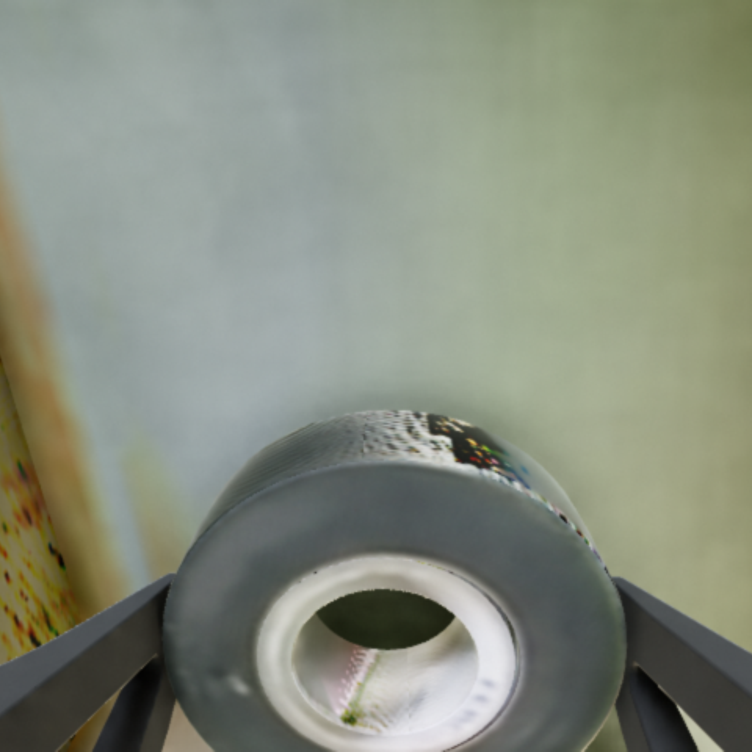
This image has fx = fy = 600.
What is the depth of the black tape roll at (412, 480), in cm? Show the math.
Actual size: about 6.8 cm
Opposite edges: (172, 581), (612, 581)
Size in the image = 612 - 172 = 440 px
Depth = focal length * actual size / size in the image = 600 * 6.8 / 440 = 9.3 cm
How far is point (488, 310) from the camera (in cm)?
11.0
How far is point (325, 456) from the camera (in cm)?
9.0
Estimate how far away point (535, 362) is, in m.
0.113
